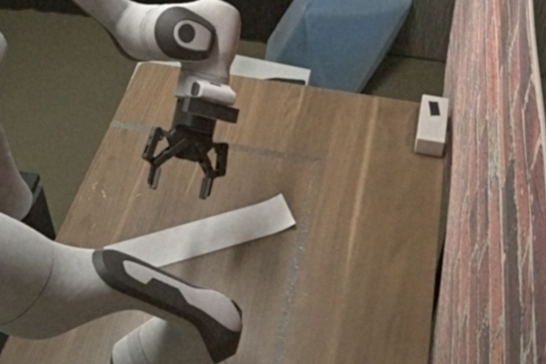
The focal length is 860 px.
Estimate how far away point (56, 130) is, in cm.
303.4
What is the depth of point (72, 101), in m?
3.14
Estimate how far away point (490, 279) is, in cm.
91.0
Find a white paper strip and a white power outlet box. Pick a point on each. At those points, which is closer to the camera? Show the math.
White paper strip: at (173, 246), depth ≈ 164.2 cm
White power outlet box: at (433, 144), depth ≈ 181.5 cm
Compare the depths: 164.2 < 181.5
Closer: white paper strip
